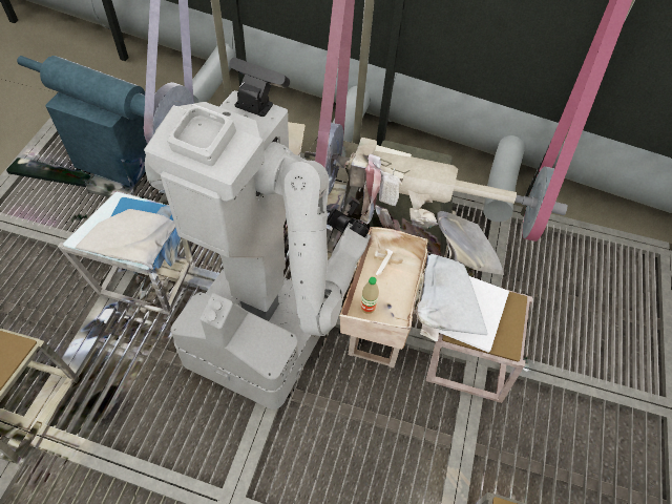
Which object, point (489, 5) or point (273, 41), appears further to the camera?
point (273, 41)

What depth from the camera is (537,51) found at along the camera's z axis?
259.6cm

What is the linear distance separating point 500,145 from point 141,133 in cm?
189.7

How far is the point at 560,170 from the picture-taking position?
2.243 meters

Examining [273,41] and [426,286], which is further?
[273,41]

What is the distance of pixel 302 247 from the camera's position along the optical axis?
65.80 inches

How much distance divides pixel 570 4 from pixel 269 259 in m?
1.624

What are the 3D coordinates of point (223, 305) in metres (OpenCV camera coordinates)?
(-0.393, 0.185, 2.022)

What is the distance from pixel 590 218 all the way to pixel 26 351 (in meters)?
2.807

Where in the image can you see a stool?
(507, 351)

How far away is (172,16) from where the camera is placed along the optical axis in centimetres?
347.3

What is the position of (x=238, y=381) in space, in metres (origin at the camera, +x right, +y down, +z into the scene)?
(-0.391, 0.522, 2.333)

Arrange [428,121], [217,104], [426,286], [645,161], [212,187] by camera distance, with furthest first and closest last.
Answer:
[217,104], [428,121], [645,161], [426,286], [212,187]

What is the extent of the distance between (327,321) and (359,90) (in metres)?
1.404

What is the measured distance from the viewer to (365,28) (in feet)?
8.158

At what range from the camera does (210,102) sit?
3596 millimetres

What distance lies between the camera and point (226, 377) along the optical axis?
232.9 centimetres

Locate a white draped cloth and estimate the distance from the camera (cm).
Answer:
(148,232), 244.5 cm

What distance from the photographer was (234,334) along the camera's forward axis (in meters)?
2.155
